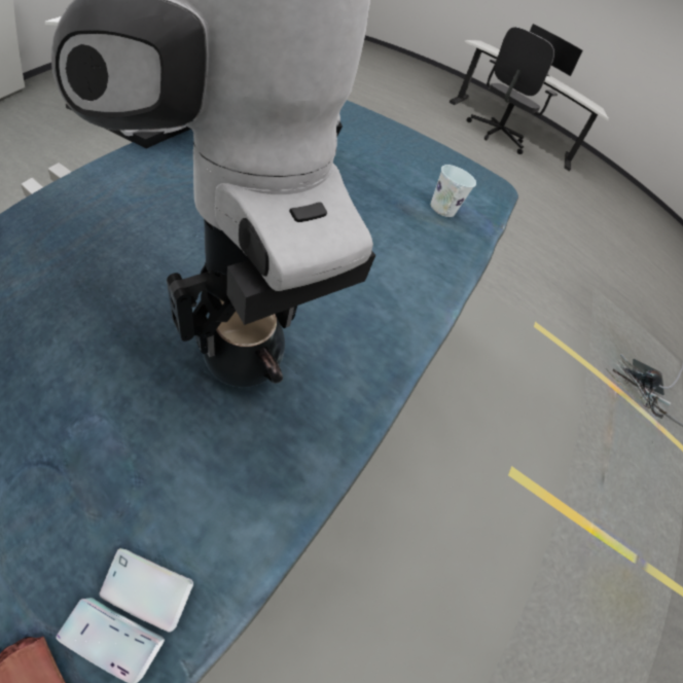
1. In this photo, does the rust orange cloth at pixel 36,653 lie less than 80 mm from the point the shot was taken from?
no
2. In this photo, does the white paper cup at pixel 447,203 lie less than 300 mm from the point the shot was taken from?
no
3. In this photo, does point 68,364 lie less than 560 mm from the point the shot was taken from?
yes
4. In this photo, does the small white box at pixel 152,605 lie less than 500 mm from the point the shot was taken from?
yes
